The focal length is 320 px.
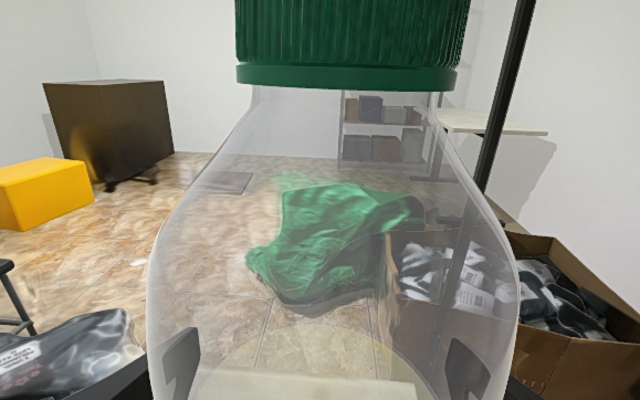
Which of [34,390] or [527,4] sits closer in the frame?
[34,390]

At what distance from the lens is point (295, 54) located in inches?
1.84

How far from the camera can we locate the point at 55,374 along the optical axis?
0.296 m

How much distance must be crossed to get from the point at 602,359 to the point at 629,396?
9.30 inches

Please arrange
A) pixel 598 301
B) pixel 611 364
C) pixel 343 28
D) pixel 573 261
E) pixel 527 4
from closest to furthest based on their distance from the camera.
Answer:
pixel 343 28 → pixel 527 4 → pixel 611 364 → pixel 598 301 → pixel 573 261

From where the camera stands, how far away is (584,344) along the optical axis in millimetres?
932

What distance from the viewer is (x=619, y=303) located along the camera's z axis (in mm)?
1144

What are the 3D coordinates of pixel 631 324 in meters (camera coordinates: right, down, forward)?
(1.072, 0.427, 1.094)

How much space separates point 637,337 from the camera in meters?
1.072

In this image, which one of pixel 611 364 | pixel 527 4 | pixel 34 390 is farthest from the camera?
pixel 611 364

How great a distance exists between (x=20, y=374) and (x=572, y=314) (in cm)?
146.3

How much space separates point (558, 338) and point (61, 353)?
46.19 inches

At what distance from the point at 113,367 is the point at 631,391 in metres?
1.489

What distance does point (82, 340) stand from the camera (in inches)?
12.94

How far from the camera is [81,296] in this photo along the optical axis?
60.16 inches

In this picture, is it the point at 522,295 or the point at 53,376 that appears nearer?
the point at 53,376

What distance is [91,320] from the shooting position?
355 millimetres

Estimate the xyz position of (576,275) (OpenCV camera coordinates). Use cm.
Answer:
(108.3, 32.0, 134.6)

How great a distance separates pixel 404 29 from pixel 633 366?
1435mm

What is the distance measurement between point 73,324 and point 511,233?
1.638m

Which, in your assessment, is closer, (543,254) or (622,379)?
(622,379)

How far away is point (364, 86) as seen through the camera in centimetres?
4.6

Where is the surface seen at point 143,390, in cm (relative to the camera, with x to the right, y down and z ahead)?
(-4.3, 4.7, 7.6)
